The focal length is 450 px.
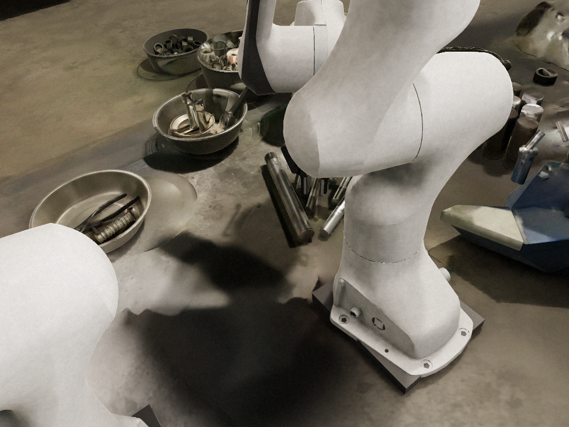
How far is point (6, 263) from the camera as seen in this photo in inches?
12.04

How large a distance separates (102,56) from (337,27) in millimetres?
1118

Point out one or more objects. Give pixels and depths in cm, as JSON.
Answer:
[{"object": "threaded metal bolt", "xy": [123, 222], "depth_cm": 87.8}, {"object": "shiny metal dish", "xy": [181, 121], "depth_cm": 111.5}, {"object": "blue angular fixture", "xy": [534, 205], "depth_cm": 71.7}, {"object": "metal rod", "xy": [317, 186], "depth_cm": 92.1}]

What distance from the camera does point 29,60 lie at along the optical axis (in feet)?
4.97

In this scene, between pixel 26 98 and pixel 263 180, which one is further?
pixel 26 98

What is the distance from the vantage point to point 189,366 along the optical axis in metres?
0.68

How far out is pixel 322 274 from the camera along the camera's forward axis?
0.78 meters

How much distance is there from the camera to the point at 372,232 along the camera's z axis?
55.8cm

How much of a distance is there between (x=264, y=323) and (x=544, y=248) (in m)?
0.45

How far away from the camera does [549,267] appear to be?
2.379 feet

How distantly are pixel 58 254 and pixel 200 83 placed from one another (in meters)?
1.08

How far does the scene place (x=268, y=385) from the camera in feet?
2.12

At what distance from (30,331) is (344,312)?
1.570 feet

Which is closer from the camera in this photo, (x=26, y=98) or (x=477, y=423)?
(x=477, y=423)

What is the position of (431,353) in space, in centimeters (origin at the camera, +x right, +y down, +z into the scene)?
(20.8, 19.9, 63.1)

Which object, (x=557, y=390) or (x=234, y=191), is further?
(x=234, y=191)

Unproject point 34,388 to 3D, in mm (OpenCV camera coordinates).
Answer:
(-181, 126, 322)

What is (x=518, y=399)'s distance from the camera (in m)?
0.60
